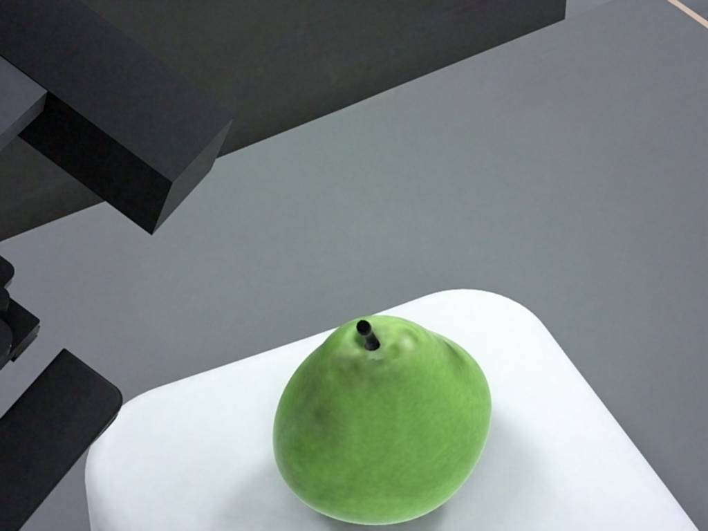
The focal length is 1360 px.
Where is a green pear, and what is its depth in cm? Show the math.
Pixel: (363, 388)
Endpoints: (289, 381), (474, 467)
Size in pixels = sqrt((474 - 289)**2 + (467 - 381)**2) = 204 px
Physical size ~ 6.6 cm
Distance from the camera = focal length * physical size / size in pixels = 1360 * 6.6 / 204 = 44.0 cm
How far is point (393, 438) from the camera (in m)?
0.418
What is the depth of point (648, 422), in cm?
61.3
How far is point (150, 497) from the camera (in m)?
0.476
